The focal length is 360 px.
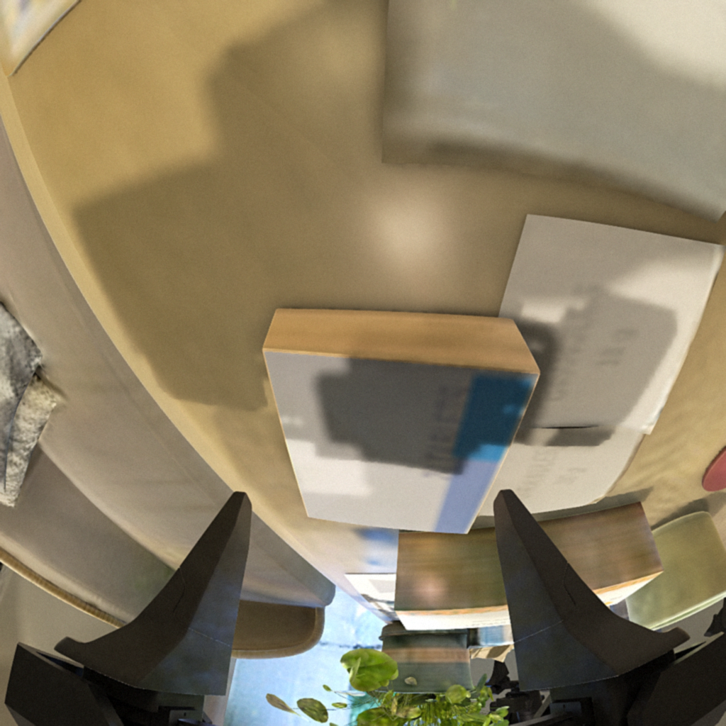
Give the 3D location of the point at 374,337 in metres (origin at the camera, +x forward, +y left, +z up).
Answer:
(0.098, -0.003, 0.007)

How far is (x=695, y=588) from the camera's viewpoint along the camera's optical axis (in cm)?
14.2

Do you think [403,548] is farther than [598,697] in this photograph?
Yes

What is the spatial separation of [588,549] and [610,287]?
0.16 meters

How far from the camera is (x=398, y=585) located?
176 millimetres

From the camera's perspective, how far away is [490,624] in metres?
0.19

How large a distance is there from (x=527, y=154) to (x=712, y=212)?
0.233ft

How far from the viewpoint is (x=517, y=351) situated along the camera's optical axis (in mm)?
92

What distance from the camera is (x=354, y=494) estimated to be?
0.14 metres

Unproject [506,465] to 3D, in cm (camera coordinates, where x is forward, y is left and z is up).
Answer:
(14.7, -6.3, -4.5)

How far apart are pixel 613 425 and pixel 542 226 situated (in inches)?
3.76

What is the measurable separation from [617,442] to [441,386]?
102mm

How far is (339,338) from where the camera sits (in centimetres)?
9.7

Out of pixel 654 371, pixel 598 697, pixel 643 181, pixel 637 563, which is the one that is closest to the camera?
pixel 598 697

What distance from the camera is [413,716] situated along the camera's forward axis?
0.27 m

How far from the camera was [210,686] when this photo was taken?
0.07 meters

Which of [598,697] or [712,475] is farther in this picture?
[712,475]
